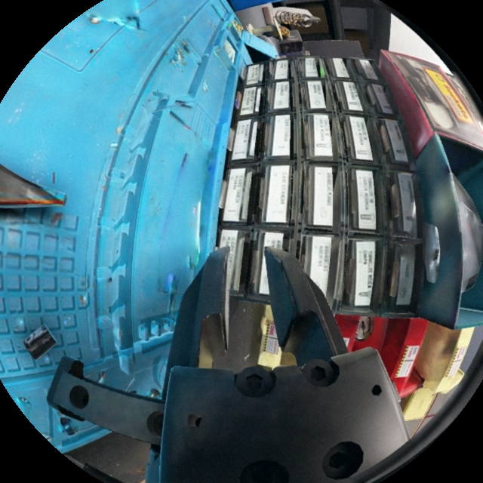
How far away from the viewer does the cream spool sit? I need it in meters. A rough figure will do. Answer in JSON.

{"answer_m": 0.19}

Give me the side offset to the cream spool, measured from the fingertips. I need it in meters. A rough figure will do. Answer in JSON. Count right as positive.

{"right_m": 0.06}

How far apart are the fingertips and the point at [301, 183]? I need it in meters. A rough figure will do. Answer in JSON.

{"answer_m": 0.06}

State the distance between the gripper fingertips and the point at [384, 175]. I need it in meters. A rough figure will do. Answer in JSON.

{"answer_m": 0.12}

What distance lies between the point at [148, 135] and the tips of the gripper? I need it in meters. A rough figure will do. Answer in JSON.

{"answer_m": 0.08}

